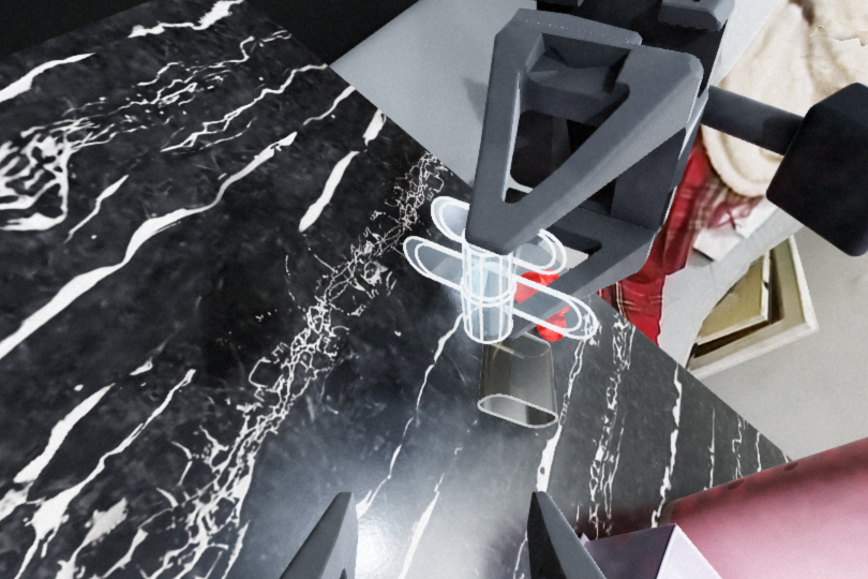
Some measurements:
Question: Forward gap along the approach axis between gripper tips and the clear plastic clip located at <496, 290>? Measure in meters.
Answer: 0.07 meters

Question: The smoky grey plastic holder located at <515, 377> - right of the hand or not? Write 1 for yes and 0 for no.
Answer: 1

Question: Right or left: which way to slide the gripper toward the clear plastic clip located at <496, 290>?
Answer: right

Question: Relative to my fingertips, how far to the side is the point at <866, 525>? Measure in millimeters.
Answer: right by 181 millimeters

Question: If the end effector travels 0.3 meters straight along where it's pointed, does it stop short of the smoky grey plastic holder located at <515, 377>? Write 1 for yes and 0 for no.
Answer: 0

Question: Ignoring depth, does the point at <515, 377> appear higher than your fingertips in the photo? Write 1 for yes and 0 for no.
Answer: 1

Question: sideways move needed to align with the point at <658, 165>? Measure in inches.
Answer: right by 3 inches

